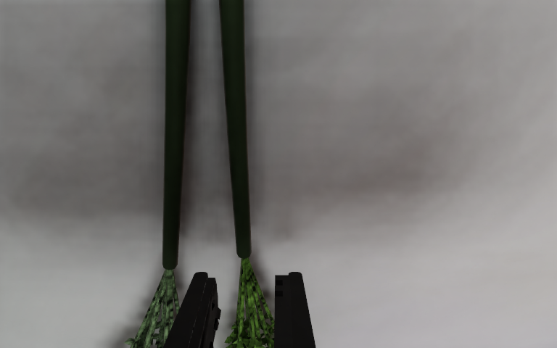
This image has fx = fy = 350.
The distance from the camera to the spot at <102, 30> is 7.1 cm.
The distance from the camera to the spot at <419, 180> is 10.9 cm.
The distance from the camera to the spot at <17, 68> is 7.4 cm.
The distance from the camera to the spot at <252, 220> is 11.4 cm.
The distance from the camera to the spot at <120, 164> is 9.4 cm.
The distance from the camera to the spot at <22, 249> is 11.3 cm.
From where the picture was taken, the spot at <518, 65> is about 8.5 cm away.
